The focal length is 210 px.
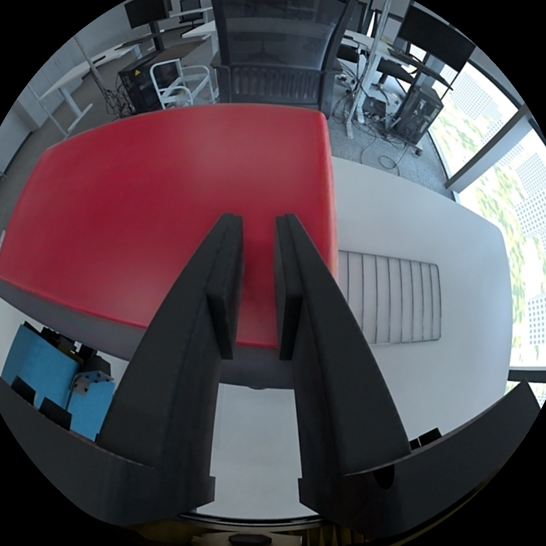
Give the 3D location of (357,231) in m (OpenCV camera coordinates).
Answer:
(0.140, -0.068, 0.323)

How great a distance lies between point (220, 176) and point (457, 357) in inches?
18.95

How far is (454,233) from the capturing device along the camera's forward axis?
1.123 feet

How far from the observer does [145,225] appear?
0.306 feet

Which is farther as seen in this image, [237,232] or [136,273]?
[136,273]

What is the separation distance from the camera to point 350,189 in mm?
344

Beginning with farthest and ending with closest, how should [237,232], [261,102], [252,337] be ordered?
[261,102] > [252,337] > [237,232]

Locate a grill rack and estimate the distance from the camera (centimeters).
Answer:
[348, 288], 29.7 centimeters

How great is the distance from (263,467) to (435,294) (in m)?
0.412

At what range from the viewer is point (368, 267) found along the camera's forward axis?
30.9 cm

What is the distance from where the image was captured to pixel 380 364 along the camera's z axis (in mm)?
274

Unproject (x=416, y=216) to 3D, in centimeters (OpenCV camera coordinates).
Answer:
(28.6, -11.0, 34.1)

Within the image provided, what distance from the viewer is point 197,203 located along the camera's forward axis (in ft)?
0.320

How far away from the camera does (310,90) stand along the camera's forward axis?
0.653m

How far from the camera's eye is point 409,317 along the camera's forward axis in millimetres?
293

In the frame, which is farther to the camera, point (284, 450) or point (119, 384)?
point (284, 450)

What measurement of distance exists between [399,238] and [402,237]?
0.033 feet

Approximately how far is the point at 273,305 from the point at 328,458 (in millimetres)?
72
